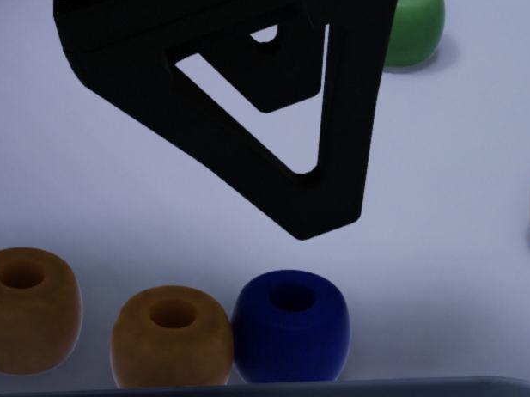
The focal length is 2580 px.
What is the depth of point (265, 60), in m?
0.581
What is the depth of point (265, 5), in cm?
48.9
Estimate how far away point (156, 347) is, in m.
0.578
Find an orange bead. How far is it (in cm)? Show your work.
Location: (16, 324)
Opposite edges: (21, 247), (21, 375)
Apparent size = 375 - 247 = 128 px
Real size: about 3.0 cm
Depth = focal length * real size / apparent size = 2580 * 3.0 / 128 = 60.5 cm
